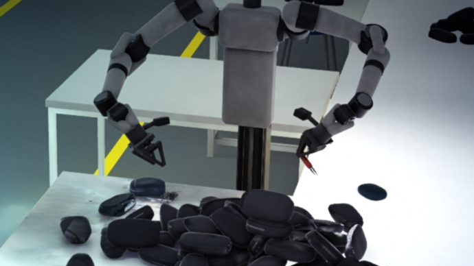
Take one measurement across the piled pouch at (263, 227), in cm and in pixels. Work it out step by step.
True size ≈ 13.5 cm
Edge pixels: (245, 226), (292, 230)
Apparent size = √((292 - 245)² + (230 - 226)²) = 47 px
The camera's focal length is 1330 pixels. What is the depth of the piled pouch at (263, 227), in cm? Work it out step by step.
Depth = focal length × true size / apparent size = 1330 × 13.5 / 47 = 382.0 cm
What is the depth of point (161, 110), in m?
4.939
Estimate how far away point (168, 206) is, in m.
3.971
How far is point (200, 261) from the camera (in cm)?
361.9
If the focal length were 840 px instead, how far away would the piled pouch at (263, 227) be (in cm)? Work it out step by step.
Depth = focal length × true size / apparent size = 840 × 13.5 / 47 = 241.3 cm
